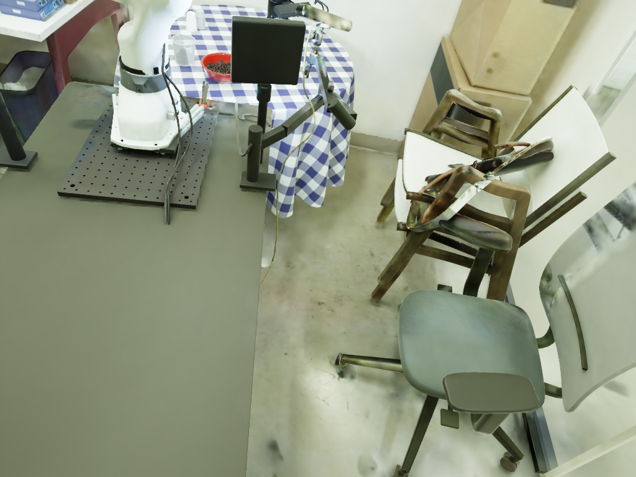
Question: From this vantage point, how far off is the blue carton at [45, 10] (feet)? Just the number.
Answer: 5.5

Question: Say which is more distant from the camera: the translucent container at [184, 46] or the office chair at [598, 348].
Answer: translucent container

Question: the depth at the red bowl at [215, 56] (feet)? Just the number.
Answer: 5.2

Question: distance from camera to the wooden chair at [448, 256] (feet)? Just the number.
Answer: 5.5

